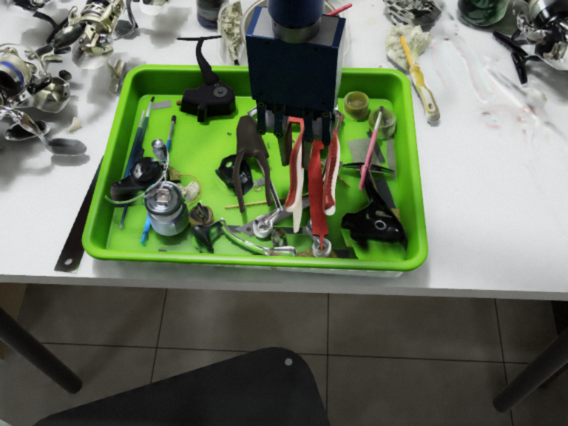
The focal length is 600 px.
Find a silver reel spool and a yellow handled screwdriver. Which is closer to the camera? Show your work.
Silver reel spool: pixel (167, 200), depth ≈ 65.8 cm
Yellow handled screwdriver: pixel (419, 84), depth ≈ 78.8 cm
Compare the depths: 65.8 < 78.8
Closer: silver reel spool
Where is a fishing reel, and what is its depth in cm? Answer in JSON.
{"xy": [103, 18], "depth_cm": 75.7}
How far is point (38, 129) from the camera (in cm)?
71.2
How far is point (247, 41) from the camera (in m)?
0.517
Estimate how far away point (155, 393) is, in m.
0.963
